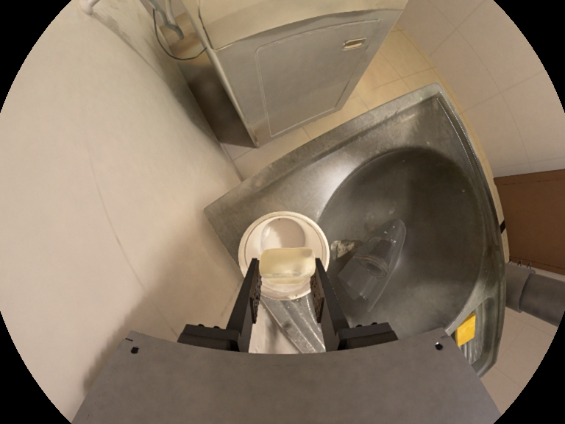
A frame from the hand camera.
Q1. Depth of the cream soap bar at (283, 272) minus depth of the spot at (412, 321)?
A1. Depth difference is -31.3 cm.

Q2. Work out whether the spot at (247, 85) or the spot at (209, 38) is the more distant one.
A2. The farther one is the spot at (247, 85).

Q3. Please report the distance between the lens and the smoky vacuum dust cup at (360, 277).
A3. Looks like 44.0 cm.

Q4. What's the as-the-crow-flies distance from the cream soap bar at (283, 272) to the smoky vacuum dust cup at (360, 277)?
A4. It comes to 37.9 cm.

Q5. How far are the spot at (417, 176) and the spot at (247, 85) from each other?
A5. Roughly 52.5 cm.

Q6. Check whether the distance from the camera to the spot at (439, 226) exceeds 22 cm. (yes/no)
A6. Yes

